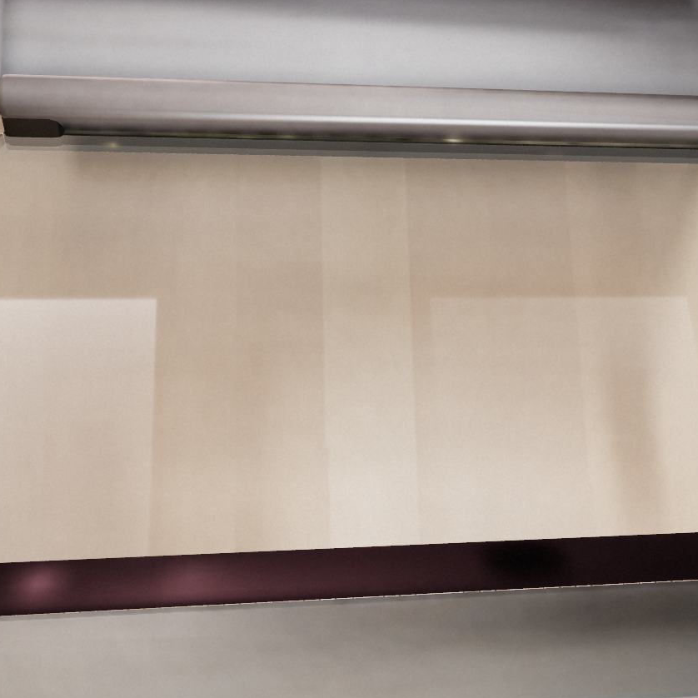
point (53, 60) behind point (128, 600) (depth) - 11.0 cm
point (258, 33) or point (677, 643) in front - point (677, 643)
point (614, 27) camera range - 22.0 cm
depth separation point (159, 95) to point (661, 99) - 3.3 cm
